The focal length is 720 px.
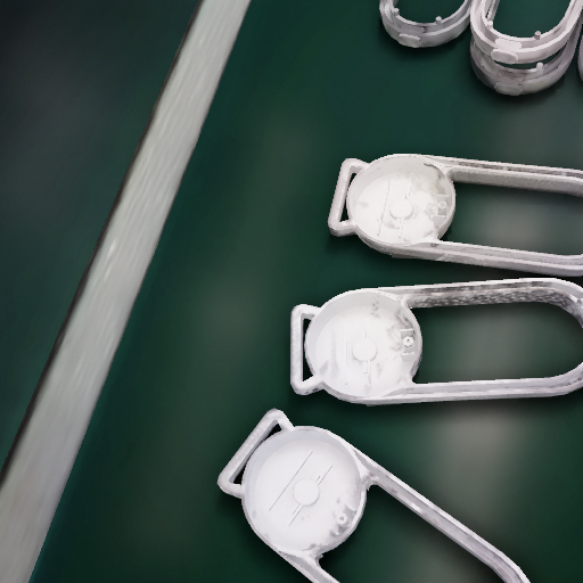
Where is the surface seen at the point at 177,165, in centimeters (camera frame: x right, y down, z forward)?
(-7.7, -8.5, 48.5)

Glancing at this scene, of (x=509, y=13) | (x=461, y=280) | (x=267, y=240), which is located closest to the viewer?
(x=461, y=280)

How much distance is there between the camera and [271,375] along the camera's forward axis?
0.41m

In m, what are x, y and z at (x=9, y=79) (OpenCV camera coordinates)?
(-0.216, -0.163, 0.553)

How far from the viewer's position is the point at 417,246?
41.4cm

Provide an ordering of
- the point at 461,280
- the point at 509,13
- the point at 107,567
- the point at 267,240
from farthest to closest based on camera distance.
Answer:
1. the point at 509,13
2. the point at 267,240
3. the point at 461,280
4. the point at 107,567

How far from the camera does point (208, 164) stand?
482 millimetres

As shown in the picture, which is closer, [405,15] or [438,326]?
[438,326]

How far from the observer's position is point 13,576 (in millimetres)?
389

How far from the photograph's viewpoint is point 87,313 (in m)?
0.45

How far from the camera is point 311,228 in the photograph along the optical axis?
44.6 centimetres

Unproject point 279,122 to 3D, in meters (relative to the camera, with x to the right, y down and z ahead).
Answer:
(-0.008, -0.114, 0.486)

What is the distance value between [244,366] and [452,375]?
117mm

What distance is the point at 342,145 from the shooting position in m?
0.47

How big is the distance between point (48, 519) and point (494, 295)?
0.900 feet

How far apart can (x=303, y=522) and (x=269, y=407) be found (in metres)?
0.07

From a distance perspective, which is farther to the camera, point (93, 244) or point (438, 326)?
point (93, 244)

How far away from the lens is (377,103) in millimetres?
477

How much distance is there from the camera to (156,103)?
1.680ft

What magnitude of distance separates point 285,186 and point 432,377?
156 mm

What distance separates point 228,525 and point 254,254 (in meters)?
0.16

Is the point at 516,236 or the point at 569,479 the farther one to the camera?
the point at 516,236

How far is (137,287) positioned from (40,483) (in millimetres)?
127
